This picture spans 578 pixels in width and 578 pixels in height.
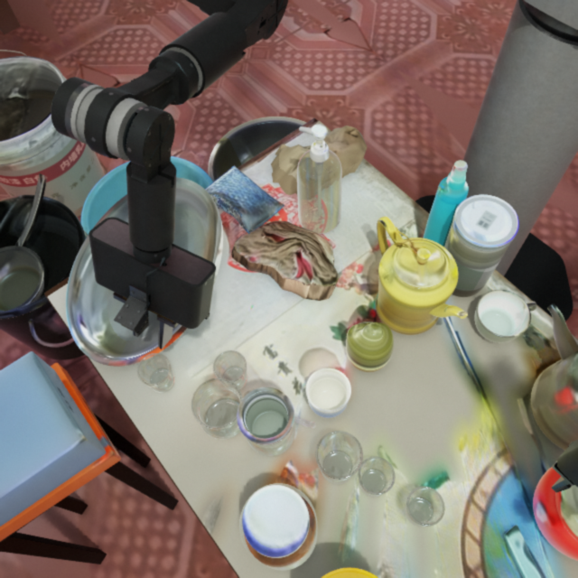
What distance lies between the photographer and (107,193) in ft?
5.225

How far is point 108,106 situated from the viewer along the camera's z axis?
508mm

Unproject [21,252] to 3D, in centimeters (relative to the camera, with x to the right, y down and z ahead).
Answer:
(-59.5, -8.1, 126.0)

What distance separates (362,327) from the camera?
80.4cm

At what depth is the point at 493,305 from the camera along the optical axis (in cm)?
87.9

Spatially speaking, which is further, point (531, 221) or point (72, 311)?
point (531, 221)

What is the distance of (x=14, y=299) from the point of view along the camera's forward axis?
126.8 cm

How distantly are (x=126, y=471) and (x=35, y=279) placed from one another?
0.566 m

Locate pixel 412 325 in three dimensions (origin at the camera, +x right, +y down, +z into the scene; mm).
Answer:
(185, 55, 851)

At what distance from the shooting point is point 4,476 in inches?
28.19

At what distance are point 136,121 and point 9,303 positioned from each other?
91.8cm

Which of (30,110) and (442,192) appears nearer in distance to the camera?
(442,192)

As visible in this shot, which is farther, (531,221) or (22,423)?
(531,221)

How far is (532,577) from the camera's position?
0.706 m

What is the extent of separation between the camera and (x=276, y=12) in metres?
0.756

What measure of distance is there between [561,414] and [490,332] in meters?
0.144

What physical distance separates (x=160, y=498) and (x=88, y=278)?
50.4cm
